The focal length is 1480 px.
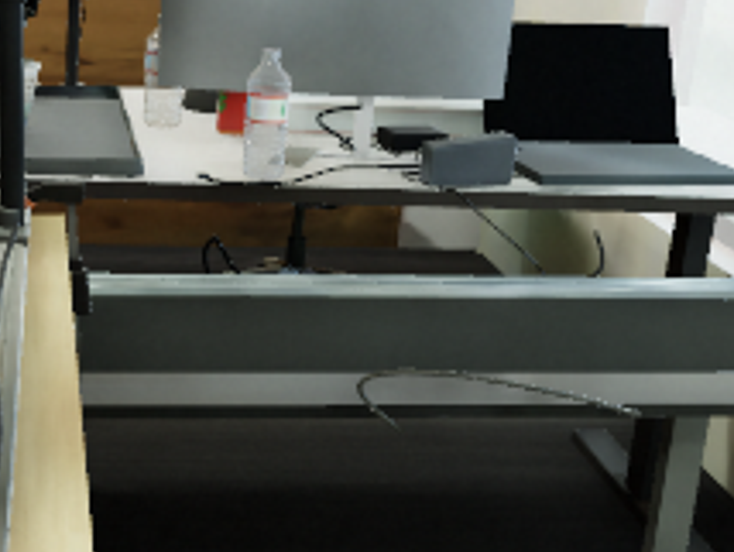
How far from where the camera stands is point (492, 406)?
2.359 meters

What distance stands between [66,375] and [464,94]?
3.919 feet

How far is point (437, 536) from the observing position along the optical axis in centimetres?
282.6

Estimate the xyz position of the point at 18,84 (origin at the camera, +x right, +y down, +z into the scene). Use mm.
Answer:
(-412, -229, 1732)

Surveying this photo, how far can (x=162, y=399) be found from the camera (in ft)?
7.028

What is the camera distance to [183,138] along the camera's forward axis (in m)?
2.542

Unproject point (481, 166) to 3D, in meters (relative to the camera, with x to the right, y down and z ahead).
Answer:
(0.176, -0.170, 2.360)

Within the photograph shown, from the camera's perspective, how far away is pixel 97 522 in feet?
8.954

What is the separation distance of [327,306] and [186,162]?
34.7cm

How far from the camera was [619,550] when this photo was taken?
9.357 ft

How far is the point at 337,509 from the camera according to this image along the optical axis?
2.893 meters

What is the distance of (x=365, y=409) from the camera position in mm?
2313

